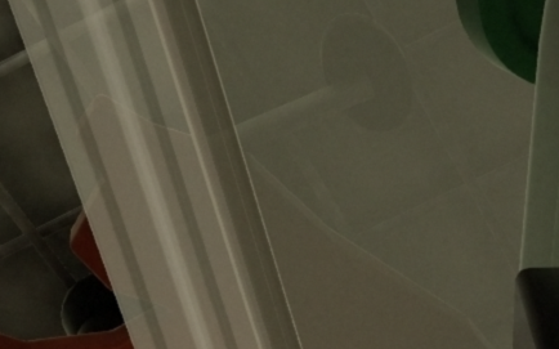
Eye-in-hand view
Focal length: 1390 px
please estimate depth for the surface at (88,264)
12.0 inches
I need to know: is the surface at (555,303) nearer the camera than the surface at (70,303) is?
Yep
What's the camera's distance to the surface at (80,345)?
12.7 inches
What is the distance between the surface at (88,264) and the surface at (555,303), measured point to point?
6.7 inches
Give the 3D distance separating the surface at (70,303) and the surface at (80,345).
1.4 inches
